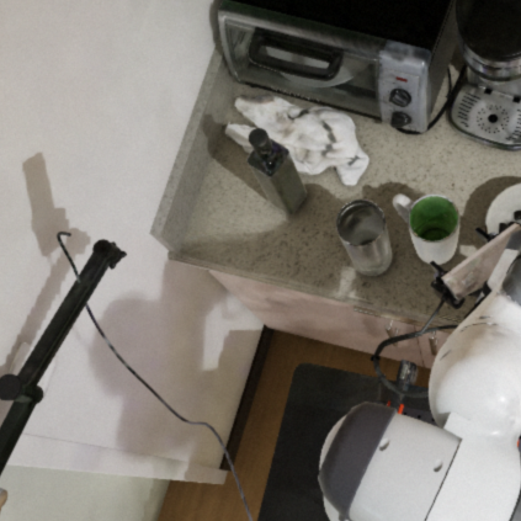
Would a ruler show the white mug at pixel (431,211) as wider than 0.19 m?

No.

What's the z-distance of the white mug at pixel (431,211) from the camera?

Looks like 1.4 m.

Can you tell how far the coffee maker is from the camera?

Around 1.2 m.

